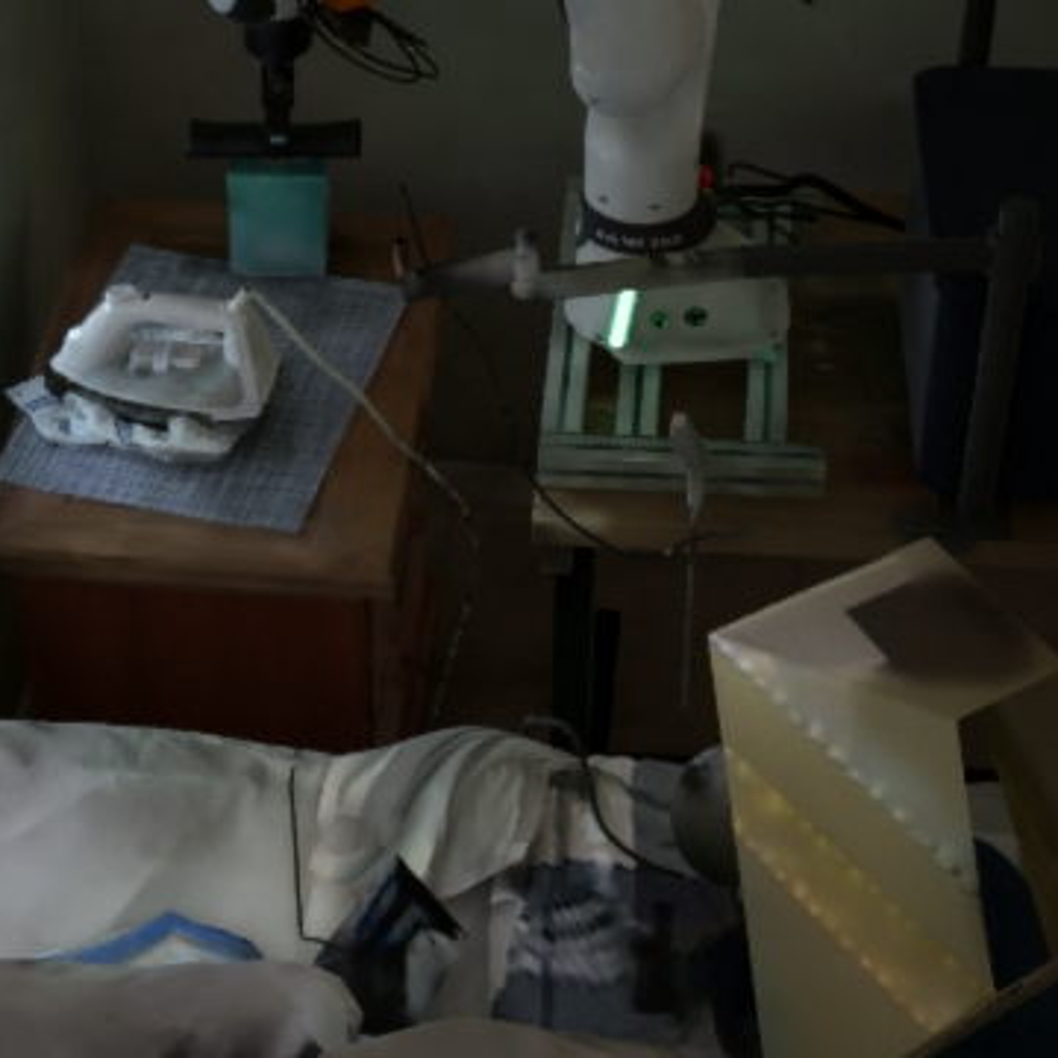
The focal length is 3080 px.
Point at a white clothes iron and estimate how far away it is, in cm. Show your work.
Position in the image: (92, 354)
Edges: (50, 360), (278, 355)
Apparent size = √((278 - 50)² + (360 - 355)²) = 228 px
Real size ≈ 24.0 cm
Distance = focal length × real size / apparent size = 3080 × 24.0 / 228 = 324.2 cm
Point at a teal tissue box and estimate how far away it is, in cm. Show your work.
Position in the image: (271, 210)
Edges: (229, 217), (328, 217)
Apparent size = 328 - 229 = 99 px
Real size ≈ 10.9 cm
Distance = focal length × real size / apparent size = 3080 × 10.9 / 99 = 339.1 cm
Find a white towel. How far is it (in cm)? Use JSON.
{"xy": [33, 398], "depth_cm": 323.0}
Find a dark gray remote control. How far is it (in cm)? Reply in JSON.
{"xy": [330, 142], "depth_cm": 335.2}
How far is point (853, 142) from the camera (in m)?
3.70
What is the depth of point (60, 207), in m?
3.72
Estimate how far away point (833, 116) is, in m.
3.68
